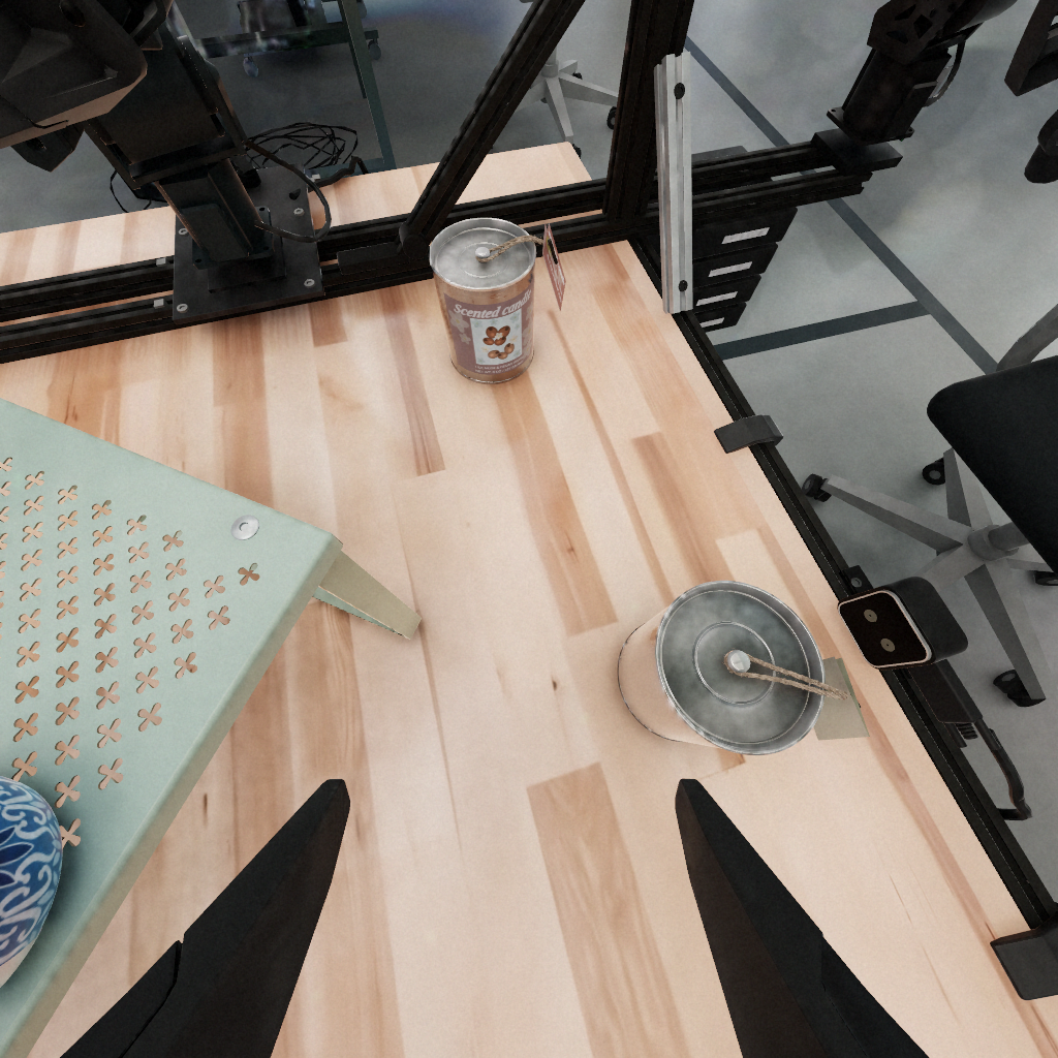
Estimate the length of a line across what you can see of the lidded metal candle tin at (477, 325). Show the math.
Physical size ≈ 7.1 cm
Endpoints: (444, 327), (534, 322)
Size in the image = √((534 − 444)² + (327 − 322)²) = 90 px
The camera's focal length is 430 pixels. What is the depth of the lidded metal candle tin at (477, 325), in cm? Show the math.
Depth = focal length × physical size ÷ size in the image = 430 × 7.1 ÷ 90 = 33.9 cm
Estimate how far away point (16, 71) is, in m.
0.127
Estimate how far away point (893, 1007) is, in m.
0.217
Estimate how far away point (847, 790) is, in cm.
25.4
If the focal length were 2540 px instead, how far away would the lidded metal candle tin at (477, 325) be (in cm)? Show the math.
Depth = focal length × physical size ÷ size in the image = 2540 × 7.1 ÷ 90 = 200.4 cm
